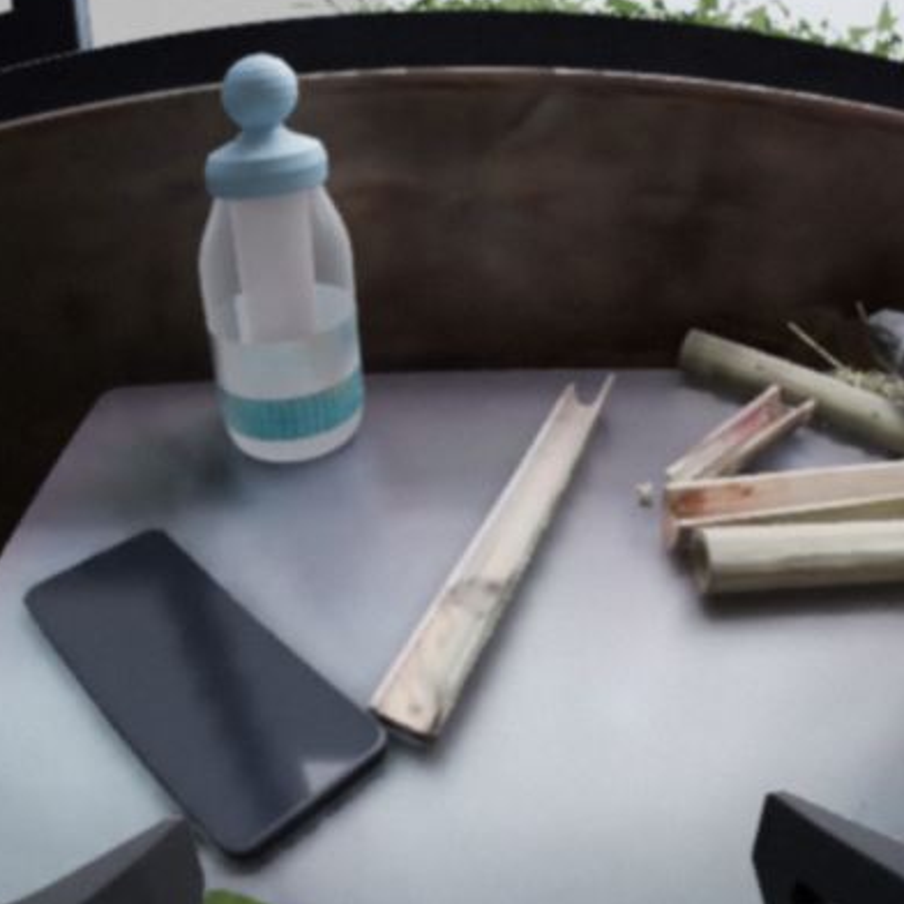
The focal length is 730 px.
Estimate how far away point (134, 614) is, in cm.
30.3
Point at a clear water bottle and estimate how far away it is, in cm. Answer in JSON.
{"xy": [259, 294], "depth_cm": 34.4}
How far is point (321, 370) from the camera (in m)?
0.380
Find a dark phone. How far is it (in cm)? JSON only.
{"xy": [270, 720], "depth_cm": 26.1}
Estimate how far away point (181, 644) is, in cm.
29.0
